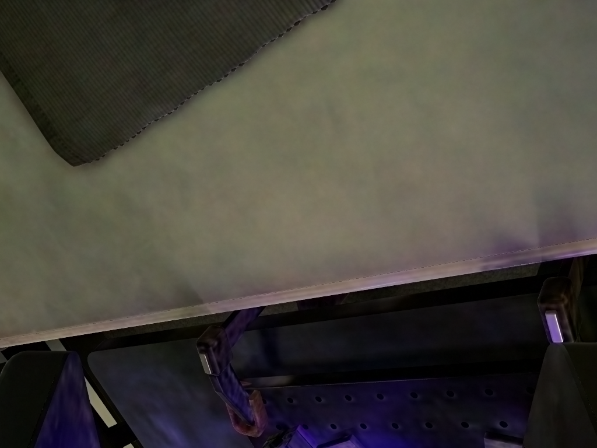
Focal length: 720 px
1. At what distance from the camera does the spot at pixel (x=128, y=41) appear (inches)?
Approximately 15.6 in.
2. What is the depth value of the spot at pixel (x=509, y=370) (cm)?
Approximately 41.7 cm.
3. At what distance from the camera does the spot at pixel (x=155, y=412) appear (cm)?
Approximately 63.7 cm.
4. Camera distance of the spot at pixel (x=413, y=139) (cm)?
Approximately 35.0 cm.
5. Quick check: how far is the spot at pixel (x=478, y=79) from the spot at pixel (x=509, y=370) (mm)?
Approximately 183 mm.
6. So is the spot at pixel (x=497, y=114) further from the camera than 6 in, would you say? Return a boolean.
True
